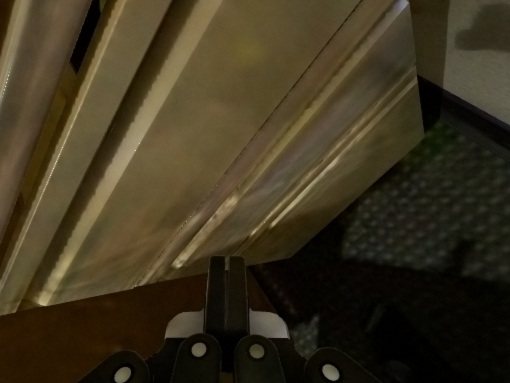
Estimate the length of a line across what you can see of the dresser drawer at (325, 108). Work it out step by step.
True size ≈ 38.0 cm
Endpoints: (196, 274), (409, 3)
Apparent size = √((409 − 196)² + (274 − 3)²) = 345 px
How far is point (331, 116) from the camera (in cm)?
26.9
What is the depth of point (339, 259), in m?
0.670
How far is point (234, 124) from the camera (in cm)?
19.9
